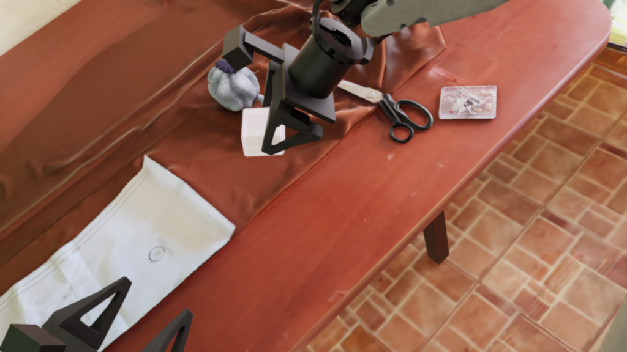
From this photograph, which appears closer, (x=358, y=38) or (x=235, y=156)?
(x=358, y=38)

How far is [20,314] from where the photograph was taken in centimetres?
74.6

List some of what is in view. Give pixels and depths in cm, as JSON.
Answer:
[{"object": "clear pin box", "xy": [459, 99], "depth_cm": 76.5}, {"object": "black handled scissors", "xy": [349, 85], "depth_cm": 84.2}]

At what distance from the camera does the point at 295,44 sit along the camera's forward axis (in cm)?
95.2

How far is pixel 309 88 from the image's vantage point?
58.3 centimetres

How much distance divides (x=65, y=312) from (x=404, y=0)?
1.442 feet

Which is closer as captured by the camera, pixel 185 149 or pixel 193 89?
pixel 185 149

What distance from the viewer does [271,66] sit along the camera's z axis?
0.636 meters

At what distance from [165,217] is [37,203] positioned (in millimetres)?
251

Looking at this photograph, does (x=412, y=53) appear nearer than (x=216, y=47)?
Yes

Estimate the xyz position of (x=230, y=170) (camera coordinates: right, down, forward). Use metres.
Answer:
(-0.127, -0.008, 0.815)

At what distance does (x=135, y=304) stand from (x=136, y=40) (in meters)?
0.603

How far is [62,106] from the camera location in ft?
3.362

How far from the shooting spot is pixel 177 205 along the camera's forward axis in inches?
31.07

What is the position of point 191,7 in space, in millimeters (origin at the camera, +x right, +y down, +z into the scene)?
(-253, -352, 1110)

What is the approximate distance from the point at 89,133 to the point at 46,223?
0.614 feet

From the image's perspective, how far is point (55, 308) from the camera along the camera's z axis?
74.3 centimetres

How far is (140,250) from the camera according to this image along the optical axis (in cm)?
76.7
